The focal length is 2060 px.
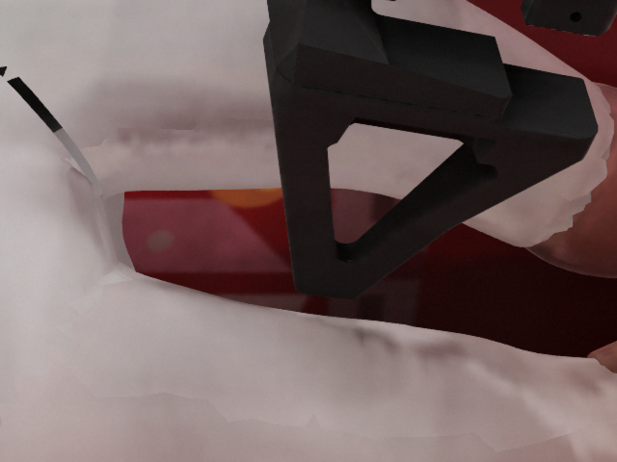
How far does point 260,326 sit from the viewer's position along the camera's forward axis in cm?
45.2

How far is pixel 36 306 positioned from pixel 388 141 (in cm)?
9.2

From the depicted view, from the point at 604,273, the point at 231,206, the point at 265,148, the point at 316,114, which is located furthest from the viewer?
the point at 231,206

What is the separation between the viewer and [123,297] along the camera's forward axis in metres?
0.45

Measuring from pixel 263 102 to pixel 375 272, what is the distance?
4.6cm

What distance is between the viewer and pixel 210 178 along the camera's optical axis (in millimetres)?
473

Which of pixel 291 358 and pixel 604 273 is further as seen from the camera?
pixel 604 273

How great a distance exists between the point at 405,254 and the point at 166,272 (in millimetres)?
122

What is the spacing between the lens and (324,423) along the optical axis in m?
0.44

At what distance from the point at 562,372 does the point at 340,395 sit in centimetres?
5.3

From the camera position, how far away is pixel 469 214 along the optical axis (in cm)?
43.5

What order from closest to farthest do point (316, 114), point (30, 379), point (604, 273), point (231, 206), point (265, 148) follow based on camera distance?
1. point (316, 114)
2. point (30, 379)
3. point (265, 148)
4. point (604, 273)
5. point (231, 206)

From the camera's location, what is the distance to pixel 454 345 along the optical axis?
46.0 cm

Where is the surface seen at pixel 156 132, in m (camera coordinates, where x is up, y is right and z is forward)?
(0.022, -0.034, 0.455)

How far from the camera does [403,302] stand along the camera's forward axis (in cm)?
53.7

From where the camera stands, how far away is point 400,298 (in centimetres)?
53.8

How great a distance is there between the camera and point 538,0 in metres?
0.40

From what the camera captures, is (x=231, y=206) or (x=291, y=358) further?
(x=231, y=206)

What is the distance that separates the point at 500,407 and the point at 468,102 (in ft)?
0.27

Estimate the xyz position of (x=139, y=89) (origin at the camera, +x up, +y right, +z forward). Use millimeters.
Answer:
(31, -37, 451)

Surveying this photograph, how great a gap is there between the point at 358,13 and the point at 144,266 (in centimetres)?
17.7

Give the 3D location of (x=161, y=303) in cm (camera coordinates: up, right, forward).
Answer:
(-1.6, -3.2, 44.8)

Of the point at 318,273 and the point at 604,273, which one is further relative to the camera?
the point at 604,273
